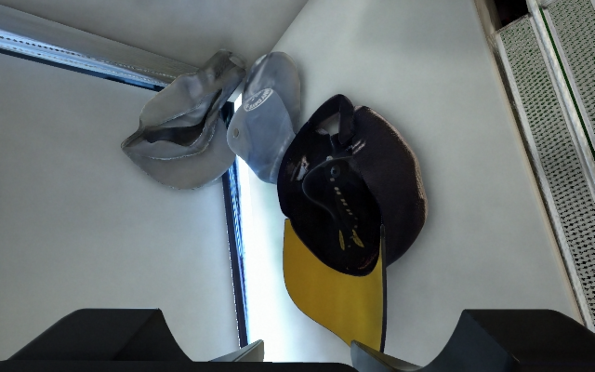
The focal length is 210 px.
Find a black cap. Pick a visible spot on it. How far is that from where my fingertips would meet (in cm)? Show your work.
Where the fingertips would meet: at (306, 345), depth ≈ 13.1 cm
Black cap: at (336, 202), depth ≈ 23.8 cm
Ahead = object depth - fingertip depth = 23.8 - 13.1 = 10.7 cm
Right of the fingertips ≈ 3.8 cm
Down from the fingertips ≈ -8.2 cm
Straight-line distance = √(ahead² + right² + down²) = √(10.7² + 3.8² + (-8.2)²) = 14.0 cm
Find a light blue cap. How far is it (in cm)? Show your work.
Location: (274, 103)
Edge pixels: (248, 166), (290, 56)
Size in the image = √((290 - 248)² + (166 - 56)²) = 118 px
Physical size ≈ 18.9 cm
Distance = focal length × physical size / size in the image = 210 × 18.9 / 118 = 33.6 cm
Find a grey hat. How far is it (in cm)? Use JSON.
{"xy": [191, 104], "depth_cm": 36.0}
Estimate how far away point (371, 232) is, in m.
0.23
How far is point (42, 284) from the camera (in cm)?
28.0
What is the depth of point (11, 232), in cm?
28.0
